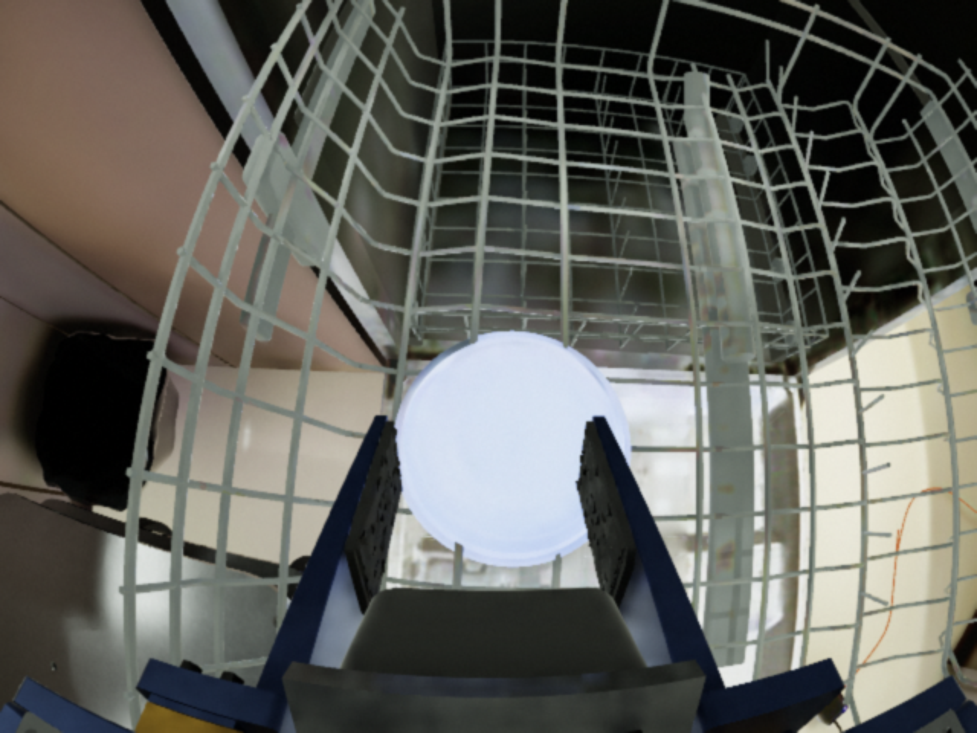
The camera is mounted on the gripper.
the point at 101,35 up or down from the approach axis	up
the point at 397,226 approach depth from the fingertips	426mm
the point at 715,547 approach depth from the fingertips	58mm
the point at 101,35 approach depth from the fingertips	99mm
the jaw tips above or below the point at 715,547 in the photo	above
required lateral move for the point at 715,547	right
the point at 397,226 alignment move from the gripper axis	105mm to the left, 4mm up
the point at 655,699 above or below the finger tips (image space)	below
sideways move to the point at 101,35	211mm to the left
